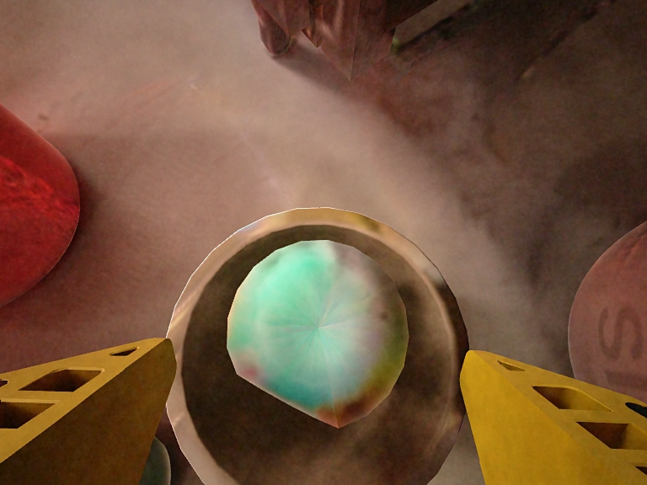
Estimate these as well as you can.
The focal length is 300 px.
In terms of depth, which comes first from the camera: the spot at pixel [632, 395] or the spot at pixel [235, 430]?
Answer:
the spot at pixel [235, 430]
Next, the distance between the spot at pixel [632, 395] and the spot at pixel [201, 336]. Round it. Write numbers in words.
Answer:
nine inches
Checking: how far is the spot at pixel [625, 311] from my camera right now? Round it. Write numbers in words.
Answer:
seven inches
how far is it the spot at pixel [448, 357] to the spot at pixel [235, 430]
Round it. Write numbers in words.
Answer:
four inches
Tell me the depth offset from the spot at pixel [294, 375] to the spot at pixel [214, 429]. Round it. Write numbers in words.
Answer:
two inches
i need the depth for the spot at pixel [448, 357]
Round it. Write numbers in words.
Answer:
five inches
